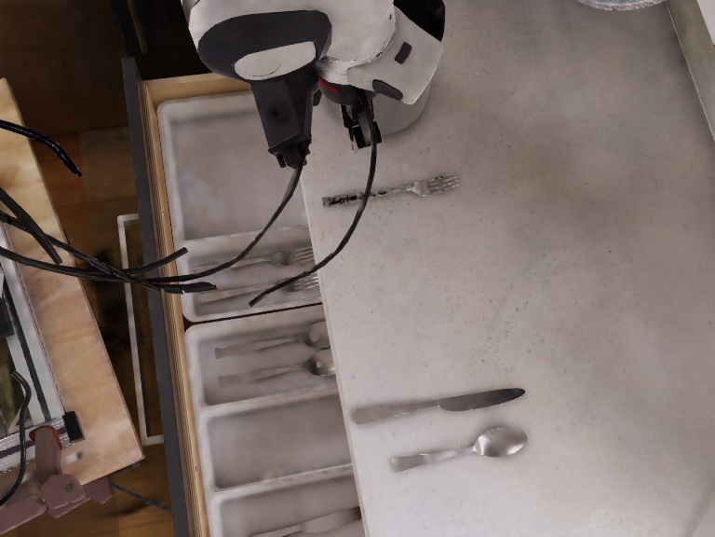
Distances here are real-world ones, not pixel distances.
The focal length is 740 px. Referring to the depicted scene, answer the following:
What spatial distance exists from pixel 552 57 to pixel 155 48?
868 mm

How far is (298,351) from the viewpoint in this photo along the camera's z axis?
1128 mm

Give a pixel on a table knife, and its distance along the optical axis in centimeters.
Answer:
[502,394], 97.4 centimeters

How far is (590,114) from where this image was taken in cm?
111.7

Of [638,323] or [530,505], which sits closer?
[530,505]

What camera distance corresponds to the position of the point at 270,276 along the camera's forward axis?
115.8cm

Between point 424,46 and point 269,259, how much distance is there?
54.4cm

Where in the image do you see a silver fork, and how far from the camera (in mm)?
(421, 185), 1051 mm

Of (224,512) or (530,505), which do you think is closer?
(530,505)

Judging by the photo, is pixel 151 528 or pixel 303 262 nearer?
pixel 303 262

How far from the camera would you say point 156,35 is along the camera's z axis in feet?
5.06

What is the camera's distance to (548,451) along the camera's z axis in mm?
962

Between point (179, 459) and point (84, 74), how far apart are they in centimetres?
100.8

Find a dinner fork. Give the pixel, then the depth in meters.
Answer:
(207, 298), 1.131 meters

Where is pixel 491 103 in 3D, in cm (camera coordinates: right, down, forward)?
(20.0, -24.6, 110.4)

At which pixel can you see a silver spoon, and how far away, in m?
[499, 444], 0.955 m

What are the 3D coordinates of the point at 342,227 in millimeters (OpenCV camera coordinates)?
(-21, -57, 1023)

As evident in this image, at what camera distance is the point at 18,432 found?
3.099 feet

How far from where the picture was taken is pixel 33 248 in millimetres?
1028

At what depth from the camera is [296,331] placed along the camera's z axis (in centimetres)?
113.7

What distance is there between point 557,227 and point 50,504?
0.76 meters
